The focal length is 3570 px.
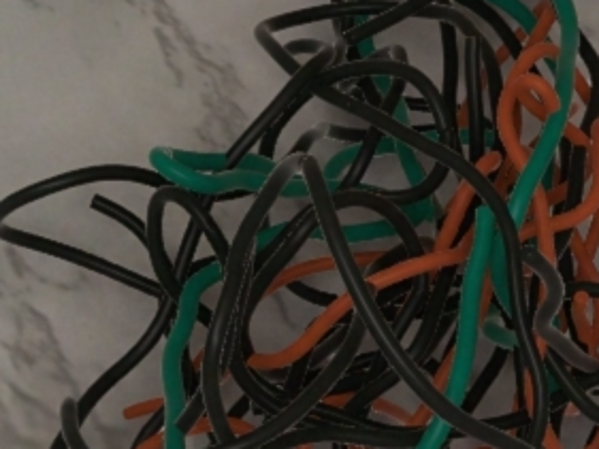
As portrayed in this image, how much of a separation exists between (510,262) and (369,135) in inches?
1.77

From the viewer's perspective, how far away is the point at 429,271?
1.748 ft

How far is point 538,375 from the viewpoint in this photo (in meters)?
0.518

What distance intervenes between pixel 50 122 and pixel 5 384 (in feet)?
0.169

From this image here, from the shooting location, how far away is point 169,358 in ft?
1.723

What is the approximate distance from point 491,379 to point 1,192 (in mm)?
90

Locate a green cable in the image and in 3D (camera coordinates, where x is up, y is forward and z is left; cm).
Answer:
(476,279), at (-0.8, 52.2, -2.6)

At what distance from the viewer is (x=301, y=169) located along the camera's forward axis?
0.463m

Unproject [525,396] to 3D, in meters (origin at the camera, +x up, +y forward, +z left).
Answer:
(-0.026, 0.545, -0.034)

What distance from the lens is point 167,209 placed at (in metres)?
0.593

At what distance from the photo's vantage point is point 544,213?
1.729 feet

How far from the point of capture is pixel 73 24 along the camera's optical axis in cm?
61.3

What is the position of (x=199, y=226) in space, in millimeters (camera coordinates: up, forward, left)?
(0, 526, 15)

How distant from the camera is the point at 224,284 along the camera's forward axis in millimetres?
485
